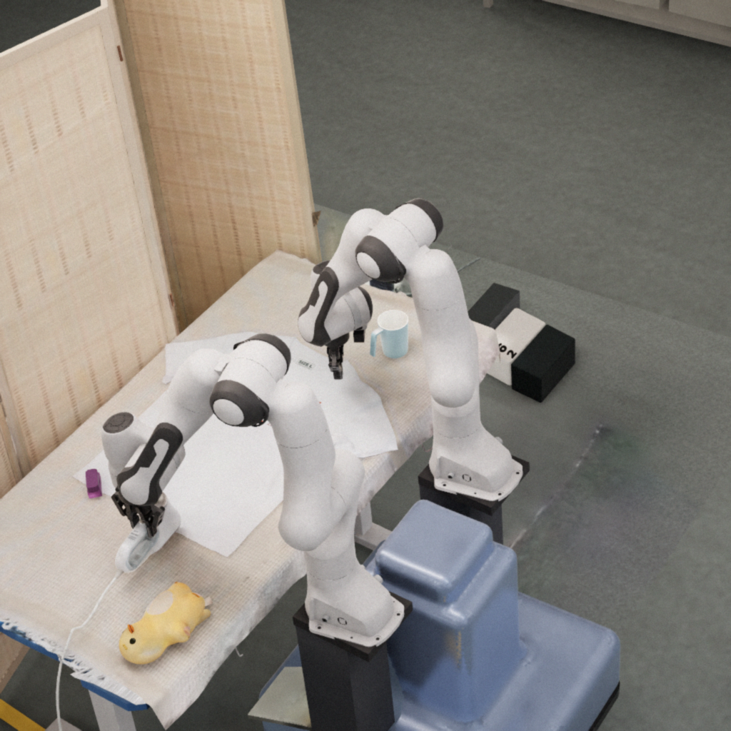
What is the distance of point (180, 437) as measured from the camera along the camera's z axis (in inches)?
146.03

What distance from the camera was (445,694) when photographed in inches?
166.58

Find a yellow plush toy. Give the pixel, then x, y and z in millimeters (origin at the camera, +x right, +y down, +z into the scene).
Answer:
[171,609], at (-422, 532, 3943)

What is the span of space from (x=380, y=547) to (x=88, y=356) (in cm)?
101.7

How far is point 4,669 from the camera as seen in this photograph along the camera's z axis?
15.794 ft

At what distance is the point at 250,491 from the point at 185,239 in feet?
3.708

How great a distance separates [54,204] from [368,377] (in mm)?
893

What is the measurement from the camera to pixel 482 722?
427.3 centimetres

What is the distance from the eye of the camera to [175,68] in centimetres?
477.3

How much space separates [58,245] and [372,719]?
1.362 meters

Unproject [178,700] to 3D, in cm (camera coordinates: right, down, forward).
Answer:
(-40.4, 72.3, 391.2)

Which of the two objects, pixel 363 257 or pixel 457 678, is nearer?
pixel 363 257

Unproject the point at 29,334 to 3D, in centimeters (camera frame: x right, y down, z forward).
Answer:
(-83.0, -7.7, 447.9)

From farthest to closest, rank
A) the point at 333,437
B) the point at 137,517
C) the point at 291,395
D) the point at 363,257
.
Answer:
1. the point at 333,437
2. the point at 137,517
3. the point at 363,257
4. the point at 291,395

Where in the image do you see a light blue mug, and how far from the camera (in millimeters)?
[395, 330], 4548 millimeters

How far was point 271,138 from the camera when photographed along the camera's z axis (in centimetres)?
480.3

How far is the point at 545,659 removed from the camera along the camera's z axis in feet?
14.507

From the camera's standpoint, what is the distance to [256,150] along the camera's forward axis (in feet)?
15.924

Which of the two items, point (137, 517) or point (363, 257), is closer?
point (363, 257)
